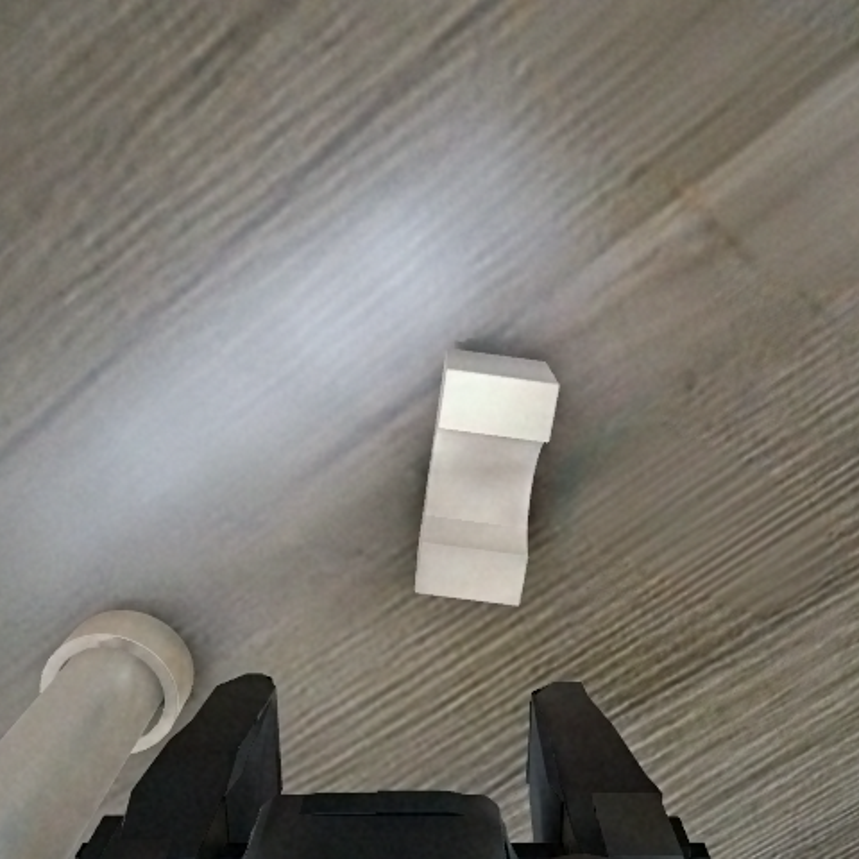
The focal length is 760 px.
**Question:** Wrist camera view: which way, up or down, to aim the gripper at the cream arch seen at [512, 414]?
**Answer:** up

**Question:** to reach the spot at pixel [731, 72] the gripper should move how much each direction in its frame
Measure in m. Leave out the unit. Positive means right and down and forward.
**Answer:** (0.082, -0.141, 0.073)

**Question:** Left or right: which way must the jaws travel to line up with the cream arch seen at [512, 414]?
**Answer:** right

